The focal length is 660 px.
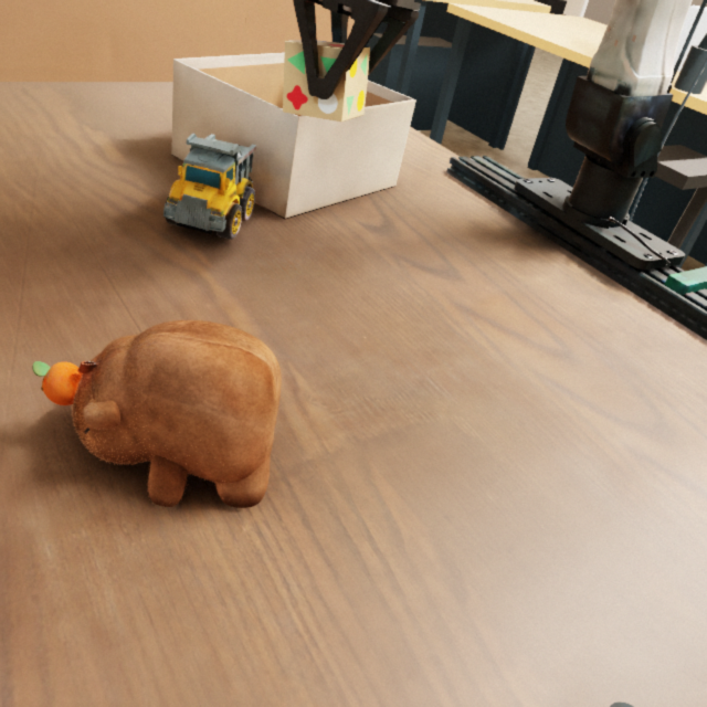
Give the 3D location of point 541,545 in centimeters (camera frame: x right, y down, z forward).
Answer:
(10.7, 10.9, 37.7)

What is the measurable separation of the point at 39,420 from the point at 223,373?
0.132m

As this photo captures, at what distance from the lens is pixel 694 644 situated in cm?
34.1

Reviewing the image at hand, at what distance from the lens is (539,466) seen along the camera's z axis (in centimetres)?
43.0

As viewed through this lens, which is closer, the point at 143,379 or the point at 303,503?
the point at 143,379

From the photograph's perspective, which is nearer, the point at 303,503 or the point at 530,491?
the point at 303,503

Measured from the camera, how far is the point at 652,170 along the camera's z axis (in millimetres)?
663

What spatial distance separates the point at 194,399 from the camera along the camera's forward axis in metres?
0.329

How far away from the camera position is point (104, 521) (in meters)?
0.338

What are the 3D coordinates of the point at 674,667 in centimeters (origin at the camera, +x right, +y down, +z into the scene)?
(15.8, 15.5, 32.8)

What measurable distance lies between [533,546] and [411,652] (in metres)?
0.103

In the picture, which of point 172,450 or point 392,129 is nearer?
point 172,450

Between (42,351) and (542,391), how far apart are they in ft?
1.156

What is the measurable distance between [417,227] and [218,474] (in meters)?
0.430

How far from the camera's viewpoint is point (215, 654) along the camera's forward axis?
0.960 ft

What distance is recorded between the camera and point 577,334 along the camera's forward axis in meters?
0.577

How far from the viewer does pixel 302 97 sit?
1.617ft
